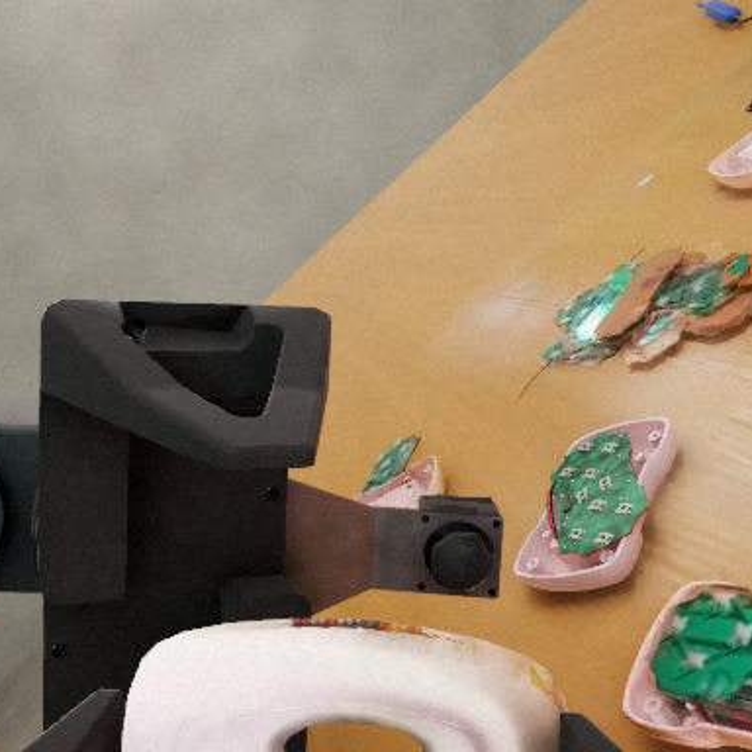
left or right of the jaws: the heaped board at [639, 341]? right
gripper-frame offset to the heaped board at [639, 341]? 6.0 in to the right, 2.5 in down, 13.7 in forward
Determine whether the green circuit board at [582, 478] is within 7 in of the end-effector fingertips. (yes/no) no
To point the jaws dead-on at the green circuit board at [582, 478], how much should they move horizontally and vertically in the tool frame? 4.0 in to the right, 3.7 in down
